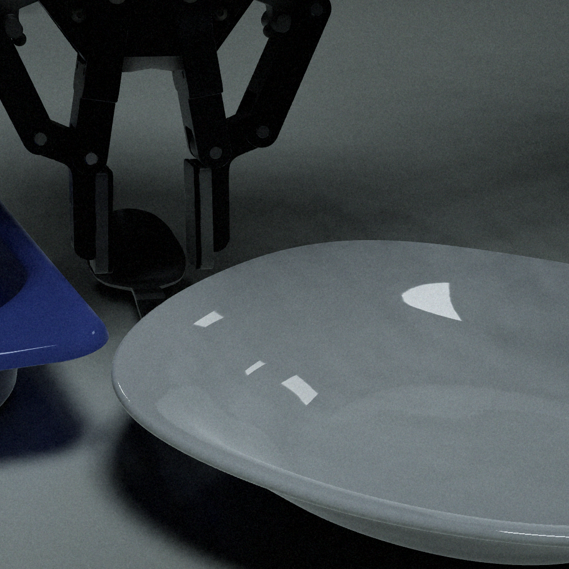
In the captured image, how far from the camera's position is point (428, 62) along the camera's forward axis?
104.3 centimetres

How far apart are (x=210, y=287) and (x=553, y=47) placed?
24.70 inches

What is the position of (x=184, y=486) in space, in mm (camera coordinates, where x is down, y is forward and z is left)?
(62, 482, 31)

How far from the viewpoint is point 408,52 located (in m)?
1.072

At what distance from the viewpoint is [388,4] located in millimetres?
1229

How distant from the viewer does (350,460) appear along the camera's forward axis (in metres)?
0.493

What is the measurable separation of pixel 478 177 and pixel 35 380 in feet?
1.071

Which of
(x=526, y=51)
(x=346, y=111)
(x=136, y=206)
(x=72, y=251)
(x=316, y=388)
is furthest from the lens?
(x=526, y=51)

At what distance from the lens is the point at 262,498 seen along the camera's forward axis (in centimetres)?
47.6

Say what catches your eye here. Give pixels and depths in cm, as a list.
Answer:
- white bowl (316, 354): 54.9 cm

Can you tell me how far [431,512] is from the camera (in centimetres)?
39.8

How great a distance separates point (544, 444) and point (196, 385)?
11.6 centimetres

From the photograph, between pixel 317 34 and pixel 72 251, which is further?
pixel 72 251

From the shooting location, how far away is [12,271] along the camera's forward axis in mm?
546

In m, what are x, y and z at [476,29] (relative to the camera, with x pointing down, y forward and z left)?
(-0.188, 1.151, -0.142)

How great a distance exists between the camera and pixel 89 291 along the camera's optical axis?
632 mm

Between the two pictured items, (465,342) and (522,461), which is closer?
(522,461)

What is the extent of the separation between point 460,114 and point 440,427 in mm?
430
